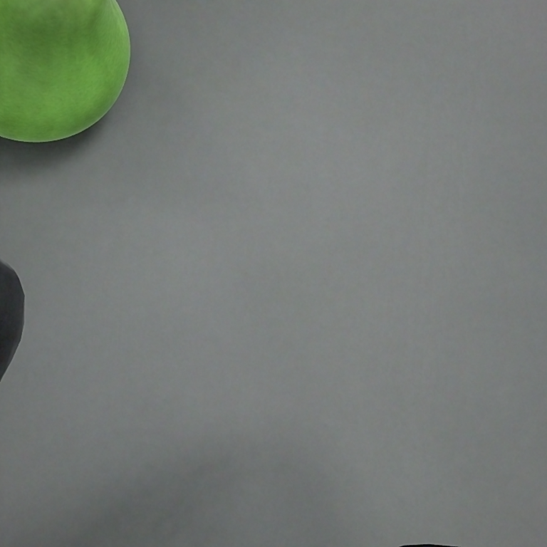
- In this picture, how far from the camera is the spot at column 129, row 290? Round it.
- The camera is 27 cm from the spot at column 129, row 290.
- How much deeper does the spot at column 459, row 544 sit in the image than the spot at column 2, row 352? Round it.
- That's about 20 cm.
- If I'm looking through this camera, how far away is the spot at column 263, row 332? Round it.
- Around 28 cm.
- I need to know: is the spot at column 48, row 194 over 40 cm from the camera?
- No.
